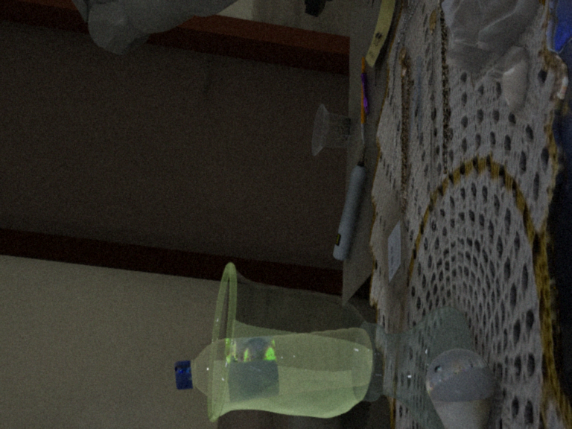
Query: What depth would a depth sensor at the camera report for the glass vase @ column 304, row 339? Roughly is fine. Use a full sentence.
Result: From the viewpoint of this photo, the glass vase @ column 304, row 339 is 88 centimeters away.
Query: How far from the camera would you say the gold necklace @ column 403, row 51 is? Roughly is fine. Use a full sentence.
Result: The gold necklace @ column 403, row 51 sits 131 centimeters from the camera.
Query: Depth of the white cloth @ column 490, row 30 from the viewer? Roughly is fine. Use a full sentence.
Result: The estimated depth of the white cloth @ column 490, row 30 from the camera is 92 centimeters.
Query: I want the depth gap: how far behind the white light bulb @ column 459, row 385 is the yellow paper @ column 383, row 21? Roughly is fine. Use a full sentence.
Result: The yellow paper @ column 383, row 21 is farther from the camera than the white light bulb @ column 459, row 385 by 68 centimeters.
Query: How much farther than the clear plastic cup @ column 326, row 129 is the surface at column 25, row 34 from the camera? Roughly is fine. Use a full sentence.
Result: The distance from the camera to the surface at column 25, row 34 exceeds that to the clear plastic cup @ column 326, row 129 by 111 centimeters.
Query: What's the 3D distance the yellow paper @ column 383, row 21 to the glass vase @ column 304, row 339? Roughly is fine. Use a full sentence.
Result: The glass vase @ column 304, row 339 lies at a distance from the yellow paper @ column 383, row 21 of about 77 centimeters.
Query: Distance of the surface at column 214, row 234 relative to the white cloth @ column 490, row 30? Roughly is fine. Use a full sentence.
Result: A string stretched from the white cloth @ column 490, row 30 to the surface at column 214, row 234 would measure 175 centimeters.
